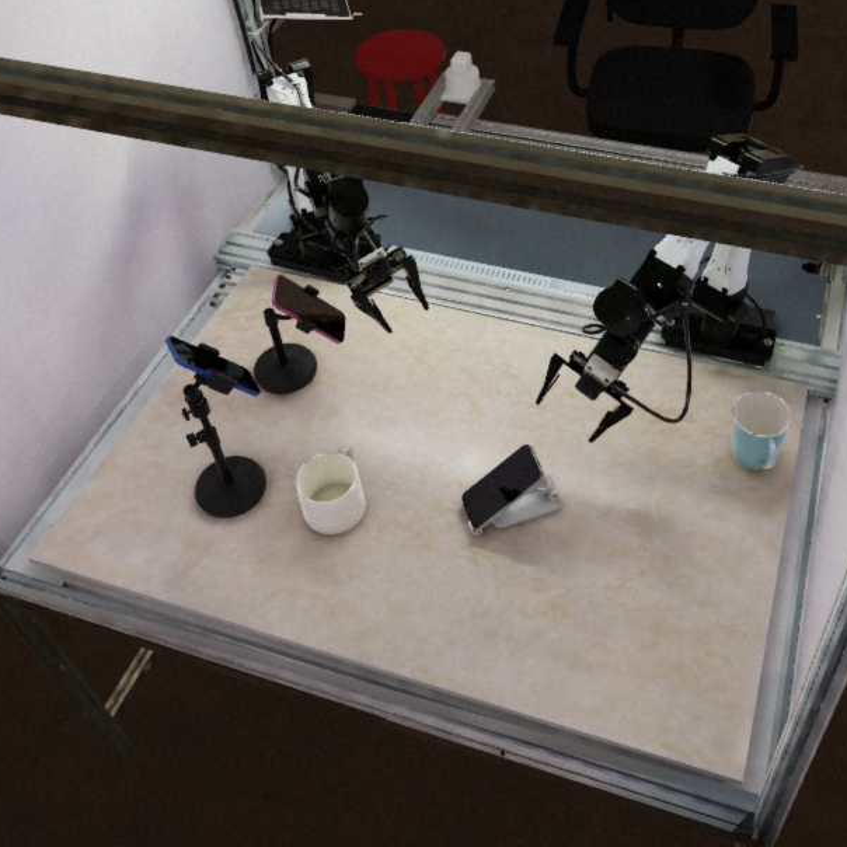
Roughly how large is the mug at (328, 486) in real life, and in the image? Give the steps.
Actual size ≈ 12.3 cm
Edges: (321, 454), (339, 532)
Size in the image = sqrt((339 - 321)^2 + (532 - 454)^2) = 80 px
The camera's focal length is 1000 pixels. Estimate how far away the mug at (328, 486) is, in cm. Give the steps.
Depth = focal length * actual size / size in the image = 1000 * 12.3 / 80 = 153.8 cm
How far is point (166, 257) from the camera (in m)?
1.885
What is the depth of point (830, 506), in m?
1.417
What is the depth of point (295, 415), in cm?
172.9
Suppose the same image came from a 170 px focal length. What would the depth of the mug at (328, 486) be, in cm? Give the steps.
Depth = focal length * actual size / size in the image = 170 * 12.3 / 80 = 26.1 cm
